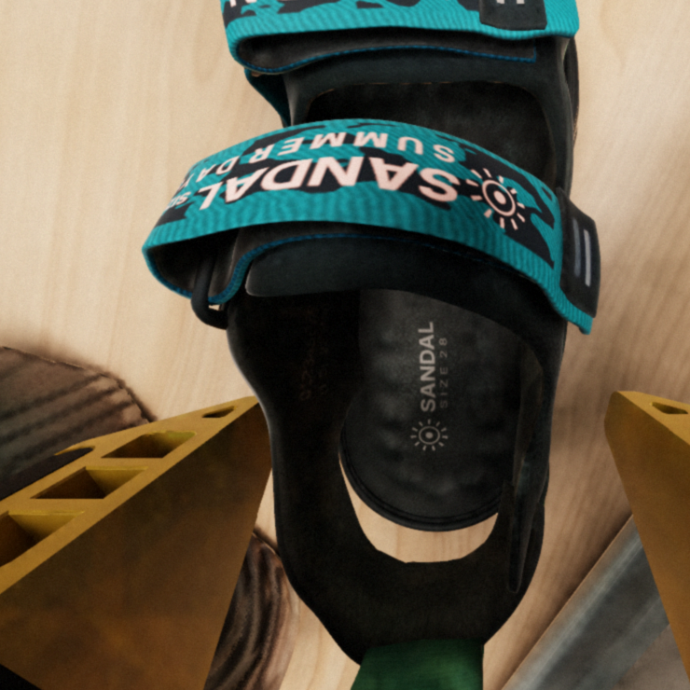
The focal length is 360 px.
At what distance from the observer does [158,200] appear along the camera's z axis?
14.6 centimetres

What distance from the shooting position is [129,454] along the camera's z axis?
0.087 m

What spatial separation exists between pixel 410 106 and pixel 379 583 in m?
0.116

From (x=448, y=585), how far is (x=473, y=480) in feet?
0.131

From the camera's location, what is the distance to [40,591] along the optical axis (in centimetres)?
5.7

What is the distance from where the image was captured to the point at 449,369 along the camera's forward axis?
105mm

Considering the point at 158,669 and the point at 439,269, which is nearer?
the point at 439,269

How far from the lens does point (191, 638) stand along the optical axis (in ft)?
0.274

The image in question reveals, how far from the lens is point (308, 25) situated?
0.059 metres

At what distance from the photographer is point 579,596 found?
141mm

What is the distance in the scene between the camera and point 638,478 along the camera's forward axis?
0.070m

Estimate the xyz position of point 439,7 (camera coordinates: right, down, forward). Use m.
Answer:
(0.018, -0.060, 0.054)

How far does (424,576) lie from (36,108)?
191 mm

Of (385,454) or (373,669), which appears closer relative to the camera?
(373,669)

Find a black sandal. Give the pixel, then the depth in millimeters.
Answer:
[401, 306], 106 millimeters

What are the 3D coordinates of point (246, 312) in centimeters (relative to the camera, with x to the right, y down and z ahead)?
(-1.4, -0.7, 7.0)

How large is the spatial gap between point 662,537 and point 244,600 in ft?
0.496

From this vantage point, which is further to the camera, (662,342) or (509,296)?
(662,342)
